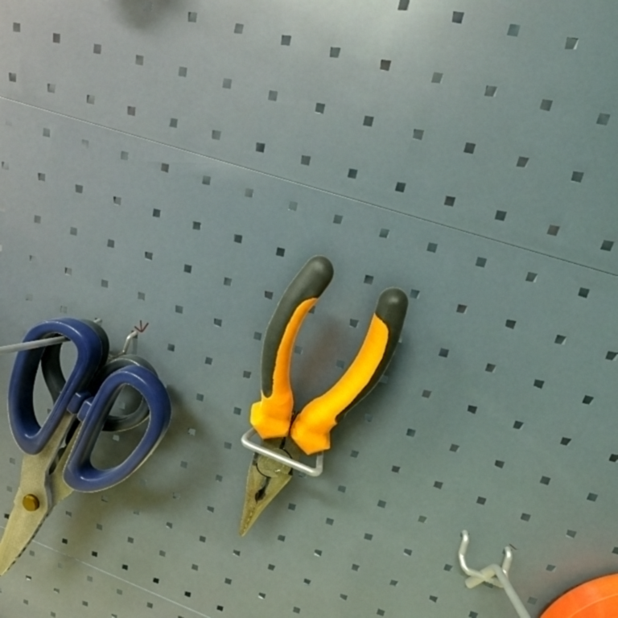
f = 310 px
Q1. How far away from the viewer does the blue handled scissors at pixel (35, 496) sit (centimeters)? Leave out the unit.
A1. 17.1

Q2. What depth would a depth sensor at the camera report for the spot at (73, 605) (centimeters)? Leave out the unit.
A2. 23.2

Q3. As seen in the photo, which lies farther from the camera: the spot at (495, 110) or the spot at (40, 282)?
A3. spot at (40, 282)

Q4. Is the camera more than 7 centimeters away from the spot at (597, 264)?
A4. yes

Q5. Would you say the spot at (484, 236) or the spot at (463, 592) is farther from the camera?
A5. spot at (463, 592)

